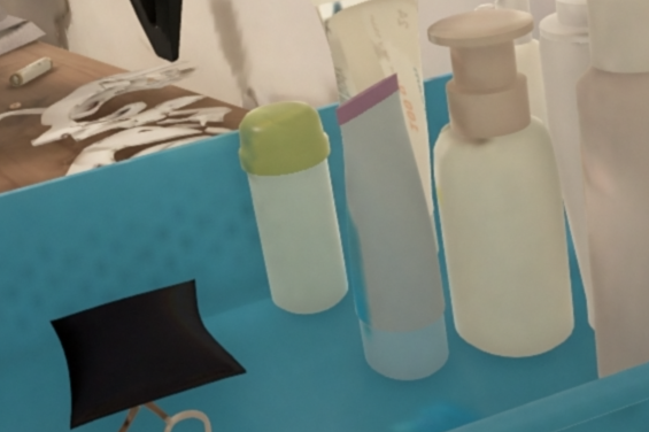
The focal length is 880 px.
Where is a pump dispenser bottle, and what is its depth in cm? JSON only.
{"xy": [519, 260], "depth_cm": 31.4}
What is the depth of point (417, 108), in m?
0.392
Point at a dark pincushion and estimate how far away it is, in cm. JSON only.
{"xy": [182, 357], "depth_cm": 33.1}
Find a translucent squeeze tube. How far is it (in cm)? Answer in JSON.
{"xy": [393, 229], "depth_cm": 31.0}
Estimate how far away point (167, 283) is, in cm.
40.7
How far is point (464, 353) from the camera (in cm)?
33.8
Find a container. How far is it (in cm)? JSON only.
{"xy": [278, 132], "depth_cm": 35.8}
